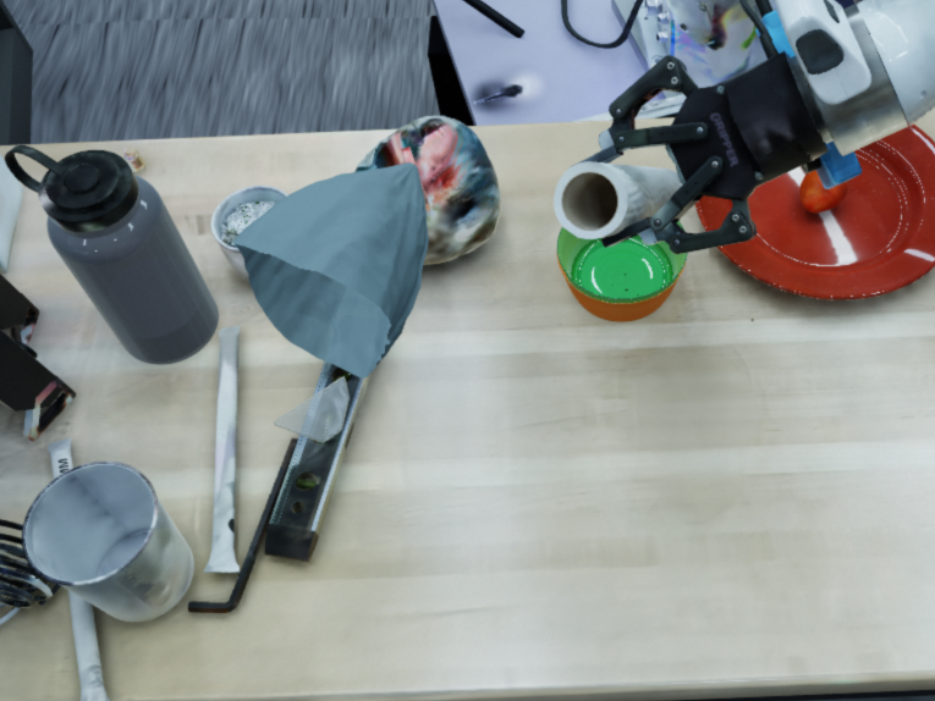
The true width of the whitish container located at <120, 524> is 0.096 m.
Measured from the camera, the whitish container located at <120, 524> is 0.894 m away.
The longest measurement of the whitish container located at <120, 524> is around 0.137 m.
